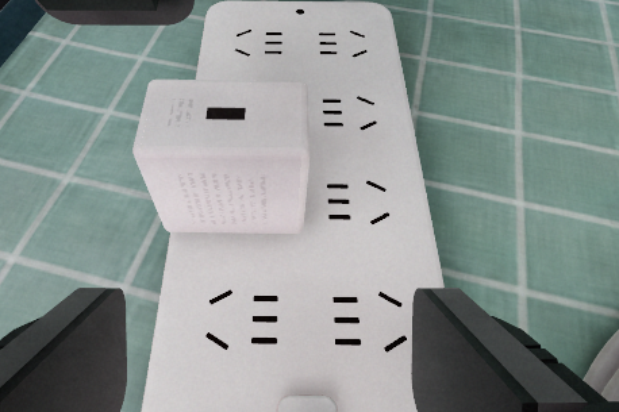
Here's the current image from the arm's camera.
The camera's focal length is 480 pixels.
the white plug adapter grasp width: 5 centimetres
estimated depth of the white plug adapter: 13 centimetres
